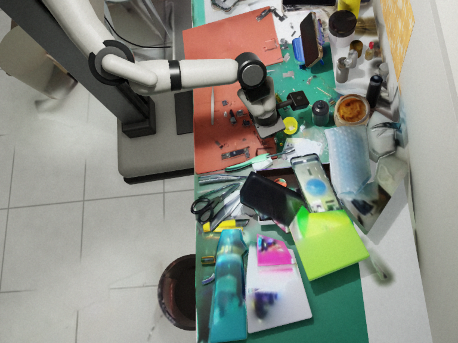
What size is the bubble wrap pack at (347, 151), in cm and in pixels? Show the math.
Actual size ≈ 16.7 cm
Edge pixels: (344, 125), (352, 191)
Size in pixels = √((352 − 344)² + (191 − 125)²) = 66 px
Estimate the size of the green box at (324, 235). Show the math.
Actual size ≈ 14.0 cm
Edge pixels: (296, 247), (353, 224)
Size in pixels = √((353 − 296)² + (247 − 224)²) = 61 px
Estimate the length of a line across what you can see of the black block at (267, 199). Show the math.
Actual size ≈ 14.9 cm
Edge pixels: (242, 185), (295, 215)
Size in pixels = √((295 − 242)² + (215 − 185)²) = 61 px
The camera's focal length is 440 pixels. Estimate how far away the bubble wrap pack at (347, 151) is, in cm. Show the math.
Depth = focal length × actual size ÷ size in pixels = 440 × 16.7 ÷ 66 = 111.3 cm
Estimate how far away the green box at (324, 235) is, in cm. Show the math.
Depth = focal length × actual size ÷ size in pixels = 440 × 14.0 ÷ 61 = 101.0 cm
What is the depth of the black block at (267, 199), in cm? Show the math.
Depth = focal length × actual size ÷ size in pixels = 440 × 14.9 ÷ 61 = 107.5 cm
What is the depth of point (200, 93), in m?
1.25
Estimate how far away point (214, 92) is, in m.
1.24
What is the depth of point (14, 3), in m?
1.11
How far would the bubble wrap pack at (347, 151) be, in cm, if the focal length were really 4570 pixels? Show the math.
Depth = focal length × actual size ÷ size in pixels = 4570 × 16.7 ÷ 66 = 1156.3 cm
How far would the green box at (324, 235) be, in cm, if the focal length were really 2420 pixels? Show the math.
Depth = focal length × actual size ÷ size in pixels = 2420 × 14.0 ÷ 61 = 555.4 cm
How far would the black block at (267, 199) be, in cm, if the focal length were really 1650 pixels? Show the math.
Depth = focal length × actual size ÷ size in pixels = 1650 × 14.9 ÷ 61 = 403.0 cm
